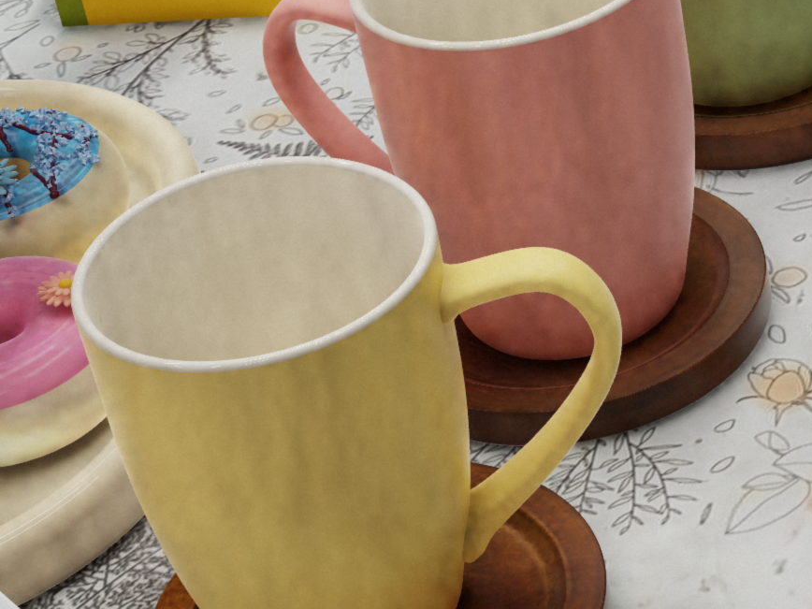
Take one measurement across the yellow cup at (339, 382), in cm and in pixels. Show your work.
True span ≈ 11.4 cm
Edge pixels: (95, 382), (612, 382)
Span in the image = 612 - 95 = 517 px
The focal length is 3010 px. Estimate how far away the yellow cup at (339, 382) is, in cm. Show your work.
Distance = focal length × true span / span in the image = 3010 × 11.4 / 517 = 66.4 cm
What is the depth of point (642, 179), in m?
0.752
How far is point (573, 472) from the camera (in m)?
0.760
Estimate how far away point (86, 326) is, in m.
0.651
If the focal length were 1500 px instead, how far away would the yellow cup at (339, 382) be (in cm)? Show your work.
Distance = focal length × true span / span in the image = 1500 × 11.4 / 517 = 33.1 cm
